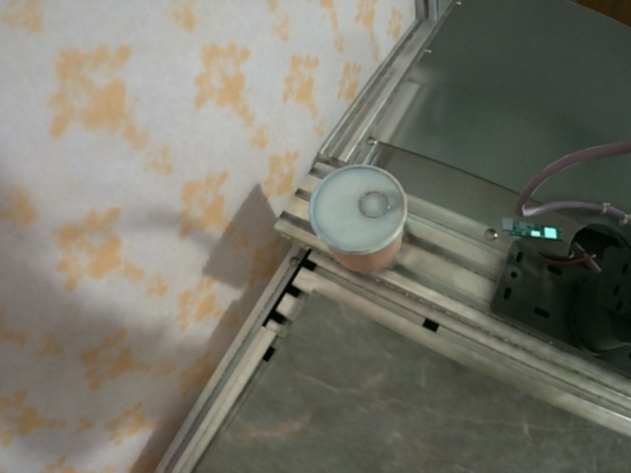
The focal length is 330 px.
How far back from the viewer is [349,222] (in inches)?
9.40

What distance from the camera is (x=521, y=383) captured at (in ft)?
0.74

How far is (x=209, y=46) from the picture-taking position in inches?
7.05

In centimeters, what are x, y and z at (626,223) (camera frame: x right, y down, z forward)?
(31.6, -1.3, 22.7)

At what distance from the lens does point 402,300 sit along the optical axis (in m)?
0.28

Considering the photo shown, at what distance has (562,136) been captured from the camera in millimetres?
285

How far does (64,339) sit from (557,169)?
33.0 cm

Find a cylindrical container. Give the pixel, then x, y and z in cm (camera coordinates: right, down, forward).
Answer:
(364, 193), at (3.7, -3.2, 24.3)

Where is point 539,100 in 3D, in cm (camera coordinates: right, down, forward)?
(27.3, -16.6, 31.1)

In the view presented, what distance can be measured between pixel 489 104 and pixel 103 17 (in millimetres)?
376

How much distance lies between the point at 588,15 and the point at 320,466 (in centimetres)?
82.1

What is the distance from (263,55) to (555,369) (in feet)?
1.18

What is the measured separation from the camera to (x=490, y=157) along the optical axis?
0.30m

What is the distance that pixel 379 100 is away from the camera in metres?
0.36

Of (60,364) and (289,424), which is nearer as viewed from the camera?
(60,364)

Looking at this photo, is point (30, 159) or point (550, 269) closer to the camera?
point (30, 159)

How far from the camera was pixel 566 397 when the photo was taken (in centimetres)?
20.5

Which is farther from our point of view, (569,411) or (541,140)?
(541,140)
